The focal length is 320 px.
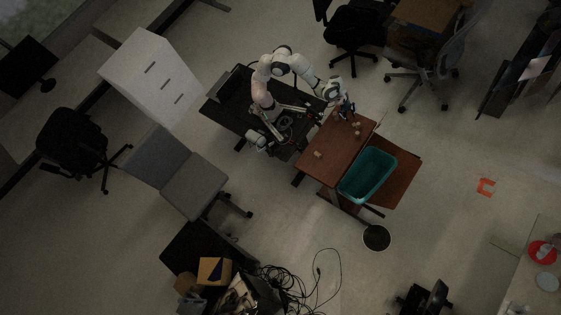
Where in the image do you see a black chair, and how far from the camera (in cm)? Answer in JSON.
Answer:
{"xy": [377, 14], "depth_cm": 306.1}

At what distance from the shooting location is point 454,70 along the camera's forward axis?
304.5 centimetres

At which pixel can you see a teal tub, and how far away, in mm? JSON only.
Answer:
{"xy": [359, 182], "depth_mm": 2293}

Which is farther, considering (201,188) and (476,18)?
(201,188)

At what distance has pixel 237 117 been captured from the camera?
268.9 cm

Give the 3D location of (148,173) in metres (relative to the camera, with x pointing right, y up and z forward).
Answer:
(-1.108, -0.135, 2.655)

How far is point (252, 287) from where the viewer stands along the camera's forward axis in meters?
2.258

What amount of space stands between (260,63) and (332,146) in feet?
2.574

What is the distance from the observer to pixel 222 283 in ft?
7.503

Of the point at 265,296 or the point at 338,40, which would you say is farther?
the point at 338,40

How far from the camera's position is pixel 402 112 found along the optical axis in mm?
3077

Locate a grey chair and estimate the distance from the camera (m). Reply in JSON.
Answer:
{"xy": [456, 48], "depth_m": 2.407}

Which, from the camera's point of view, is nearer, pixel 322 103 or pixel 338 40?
pixel 322 103

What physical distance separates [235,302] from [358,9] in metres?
2.835

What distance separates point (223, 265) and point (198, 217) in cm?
56.6

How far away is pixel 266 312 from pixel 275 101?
5.444 ft

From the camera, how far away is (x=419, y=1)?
2.454 meters

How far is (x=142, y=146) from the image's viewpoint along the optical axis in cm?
246.6

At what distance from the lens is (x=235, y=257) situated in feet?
8.187

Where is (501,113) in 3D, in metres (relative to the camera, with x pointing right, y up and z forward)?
(1.934, 0.387, 2.779)
